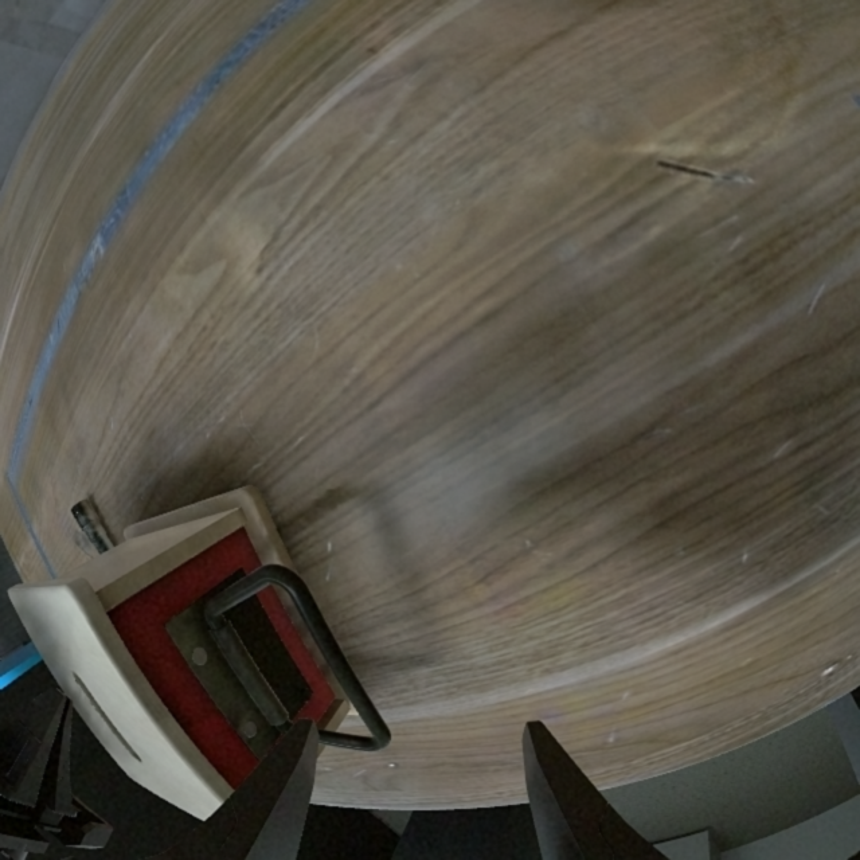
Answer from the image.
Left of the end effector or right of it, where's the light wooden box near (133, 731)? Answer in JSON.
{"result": "left"}
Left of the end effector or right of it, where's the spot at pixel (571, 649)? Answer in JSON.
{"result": "right"}
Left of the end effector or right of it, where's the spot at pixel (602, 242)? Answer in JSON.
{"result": "right"}
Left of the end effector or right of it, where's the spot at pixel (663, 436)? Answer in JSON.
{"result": "right"}
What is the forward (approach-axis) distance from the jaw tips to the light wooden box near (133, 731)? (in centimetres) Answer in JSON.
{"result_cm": 1.0}
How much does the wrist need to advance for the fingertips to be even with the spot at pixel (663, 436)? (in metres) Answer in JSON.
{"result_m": 0.064}
